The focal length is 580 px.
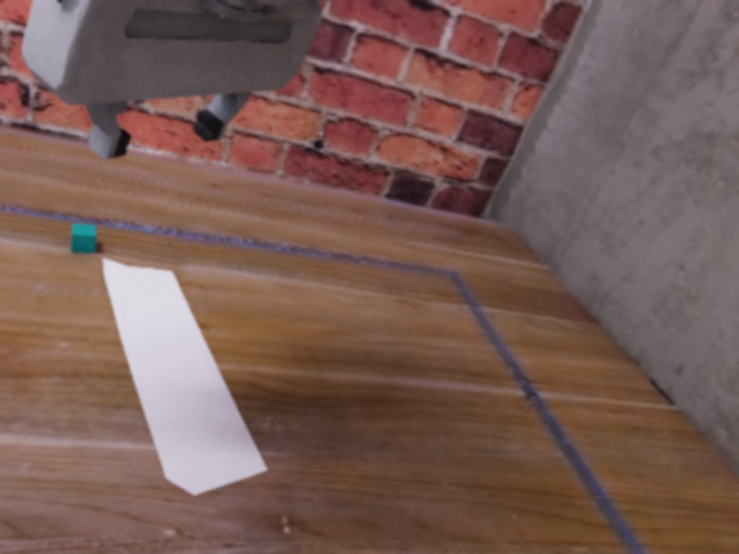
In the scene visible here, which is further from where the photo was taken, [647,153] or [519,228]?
[519,228]

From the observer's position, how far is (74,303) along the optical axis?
57.4 centimetres

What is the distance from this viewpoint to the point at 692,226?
79.9cm

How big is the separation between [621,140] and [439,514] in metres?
0.710

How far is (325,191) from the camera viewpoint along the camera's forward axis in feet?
3.415

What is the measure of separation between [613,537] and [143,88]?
0.533 metres

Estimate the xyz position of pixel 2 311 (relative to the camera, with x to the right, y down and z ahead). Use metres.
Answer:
(-0.350, 0.033, 0.533)

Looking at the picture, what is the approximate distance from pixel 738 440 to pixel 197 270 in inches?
26.25

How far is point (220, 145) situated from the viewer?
97.6cm

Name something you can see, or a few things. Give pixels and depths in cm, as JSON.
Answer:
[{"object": "white paper strip", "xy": [191, 423], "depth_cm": 48.9}]

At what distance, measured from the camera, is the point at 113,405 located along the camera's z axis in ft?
1.577

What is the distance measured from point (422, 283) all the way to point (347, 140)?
330mm

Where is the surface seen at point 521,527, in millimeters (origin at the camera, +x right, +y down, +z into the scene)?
(132, 218, 510)

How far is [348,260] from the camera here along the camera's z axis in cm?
83.8

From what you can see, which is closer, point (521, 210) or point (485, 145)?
point (485, 145)

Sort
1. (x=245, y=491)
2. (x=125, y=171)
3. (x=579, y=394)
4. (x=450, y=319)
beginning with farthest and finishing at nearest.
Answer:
(x=125, y=171) → (x=450, y=319) → (x=579, y=394) → (x=245, y=491)

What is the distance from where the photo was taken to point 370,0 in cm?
91.5

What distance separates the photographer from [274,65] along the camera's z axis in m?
0.407
